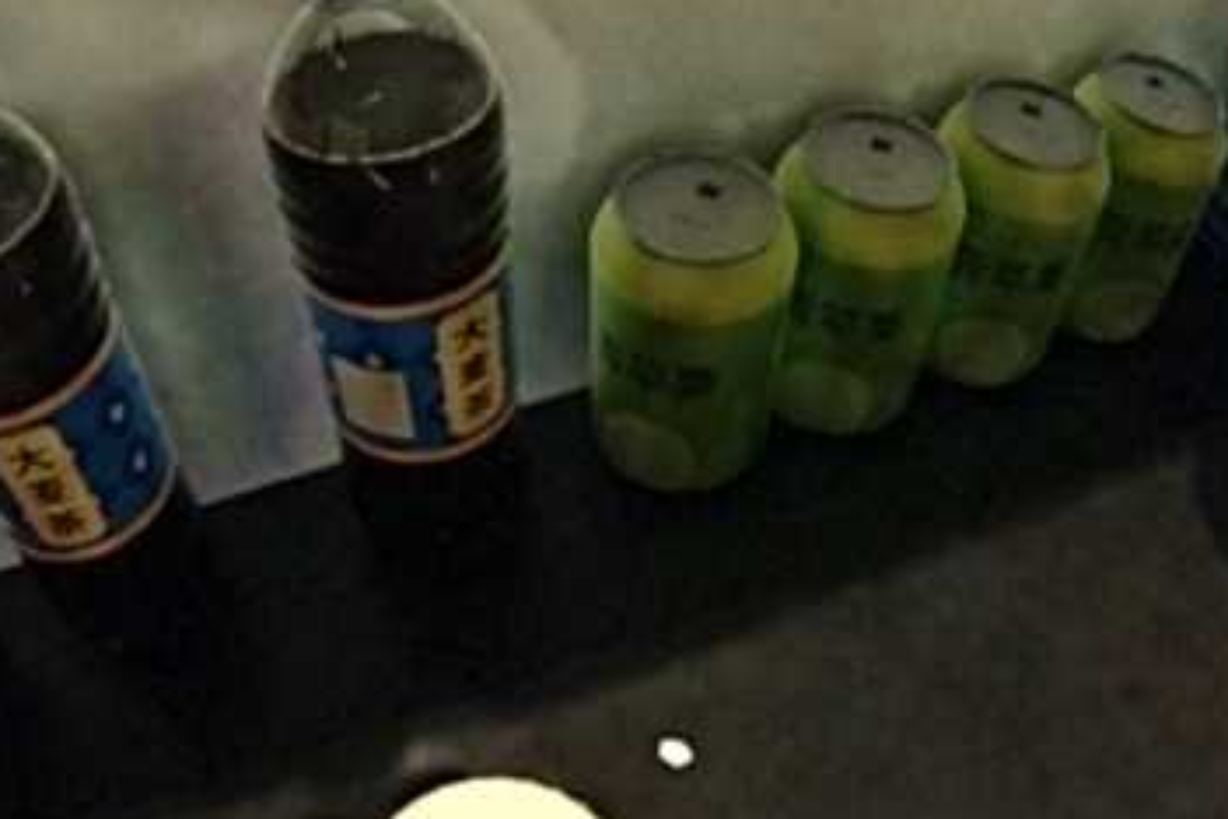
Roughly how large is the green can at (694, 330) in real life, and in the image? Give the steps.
True span ≈ 12.0 cm
Edge pixels: (694, 150), (694, 490)
Apparent span = 490 - 150 = 340 px
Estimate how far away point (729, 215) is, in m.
0.362
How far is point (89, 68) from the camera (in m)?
0.291
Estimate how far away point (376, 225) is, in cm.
28.4
